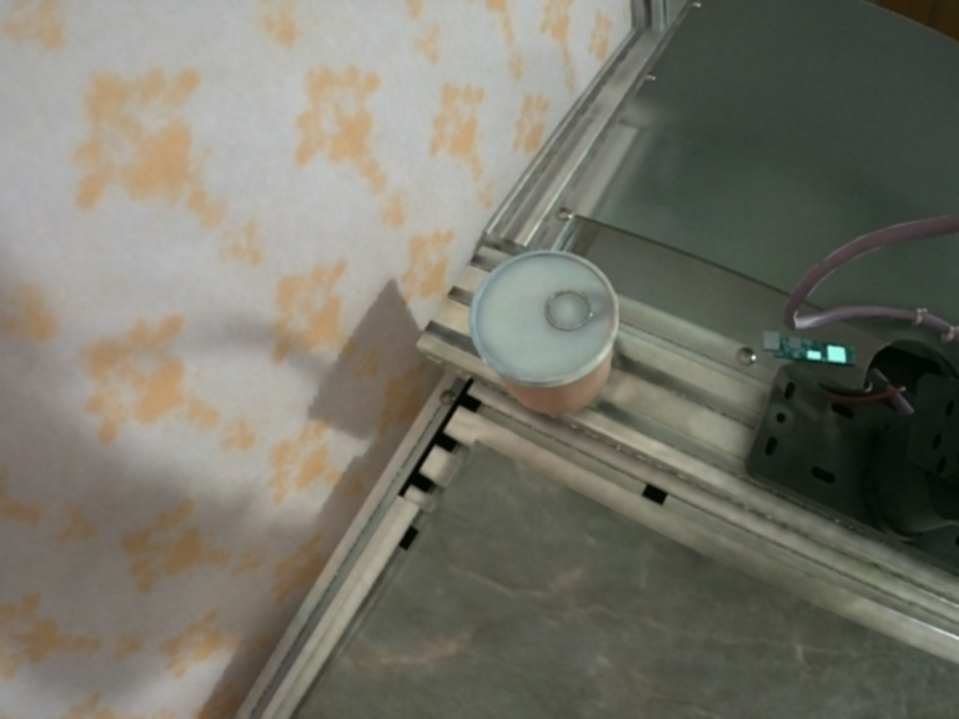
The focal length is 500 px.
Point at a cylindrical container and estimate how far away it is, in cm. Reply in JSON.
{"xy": [553, 293], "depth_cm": 24.3}
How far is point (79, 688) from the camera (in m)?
0.163
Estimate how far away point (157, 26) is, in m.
0.115
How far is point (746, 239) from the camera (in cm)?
29.6
